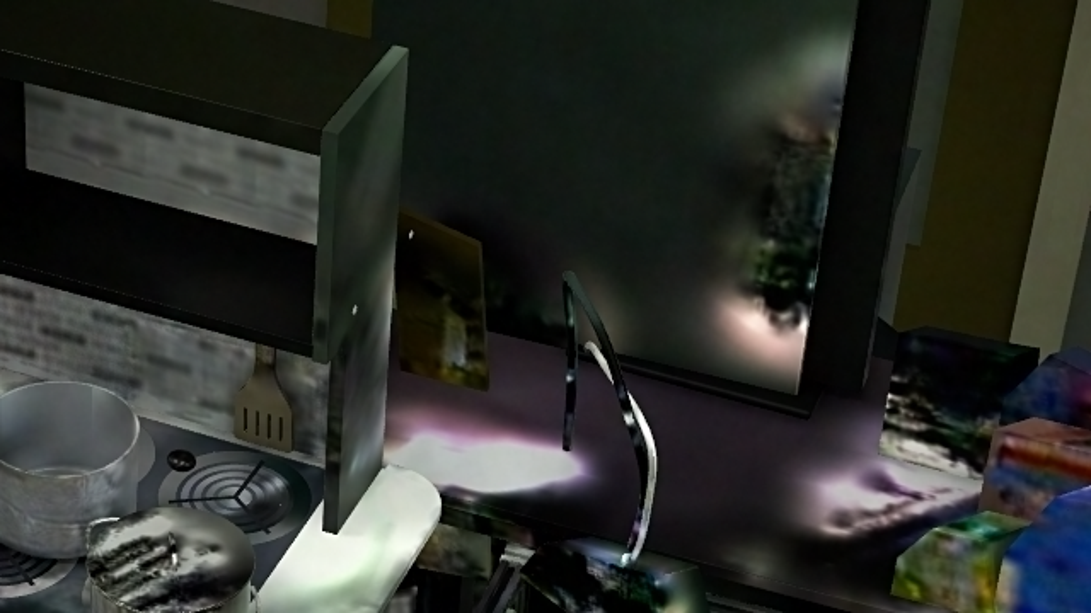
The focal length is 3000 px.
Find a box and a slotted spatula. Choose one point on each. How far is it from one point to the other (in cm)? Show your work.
Box: at (953, 419), depth ~ 246.1 cm
Slotted spatula: at (263, 390), depth ~ 233.6 cm
Offset in the image plane ~ 55.5 cm
Depth offset = 246.1 - 233.6 = 12.5 cm
Total distance = sqrt(offset in the image plane**2 + depth offset**2) = sqrt(55.5**2 + 12.5**2) = 56.9 cm
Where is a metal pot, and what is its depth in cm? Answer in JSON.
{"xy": [239, 605], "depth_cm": 215.8}
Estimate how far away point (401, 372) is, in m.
2.550
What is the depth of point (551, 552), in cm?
223.5
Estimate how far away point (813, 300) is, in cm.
251.7
